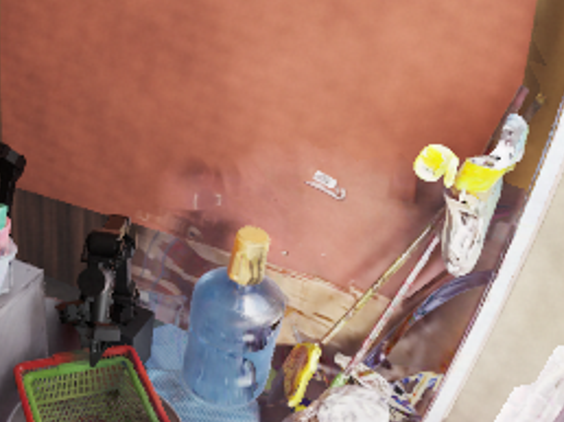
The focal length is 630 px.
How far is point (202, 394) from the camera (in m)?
1.806
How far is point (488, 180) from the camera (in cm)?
124.5
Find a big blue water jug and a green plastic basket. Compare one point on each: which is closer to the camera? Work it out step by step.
Big blue water jug: pixel (217, 333), depth: about 165.9 cm
Green plastic basket: pixel (125, 396), depth: about 131.9 cm
Compare the depths: 131.9 < 165.9
Answer: green plastic basket
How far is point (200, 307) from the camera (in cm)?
167.7
